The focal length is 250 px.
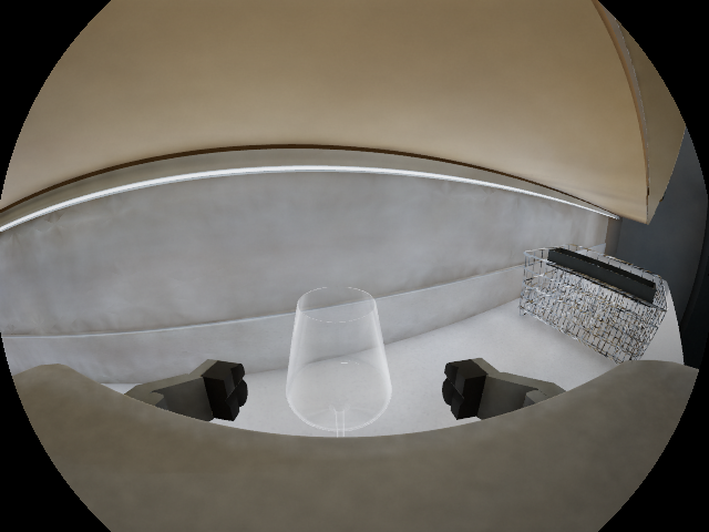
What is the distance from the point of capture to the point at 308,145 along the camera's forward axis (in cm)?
21.4

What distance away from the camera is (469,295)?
0.513 m

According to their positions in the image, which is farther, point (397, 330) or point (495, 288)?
point (495, 288)

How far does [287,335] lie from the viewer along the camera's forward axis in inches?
14.37

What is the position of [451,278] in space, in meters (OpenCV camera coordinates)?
(0.201, 0.026, 0.488)

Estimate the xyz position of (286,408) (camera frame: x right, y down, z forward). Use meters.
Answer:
(-0.095, 0.199, 0.299)

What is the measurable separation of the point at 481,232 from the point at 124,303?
2.200 feet

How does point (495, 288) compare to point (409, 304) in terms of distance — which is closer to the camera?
point (409, 304)

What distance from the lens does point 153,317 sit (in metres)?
0.279

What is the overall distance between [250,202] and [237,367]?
267 millimetres

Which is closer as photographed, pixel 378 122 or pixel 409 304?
pixel 378 122

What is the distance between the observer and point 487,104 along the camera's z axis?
0.262 feet

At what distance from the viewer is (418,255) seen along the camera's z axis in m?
0.433

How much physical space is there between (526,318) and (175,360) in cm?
75.2

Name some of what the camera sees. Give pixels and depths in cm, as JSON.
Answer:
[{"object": "wine glass", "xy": [327, 360], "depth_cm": 13.3}, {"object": "container", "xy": [628, 285], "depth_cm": 24.8}]

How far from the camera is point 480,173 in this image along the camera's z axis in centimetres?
31.0

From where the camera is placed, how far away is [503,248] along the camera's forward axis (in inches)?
21.30

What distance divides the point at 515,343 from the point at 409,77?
53.4 centimetres
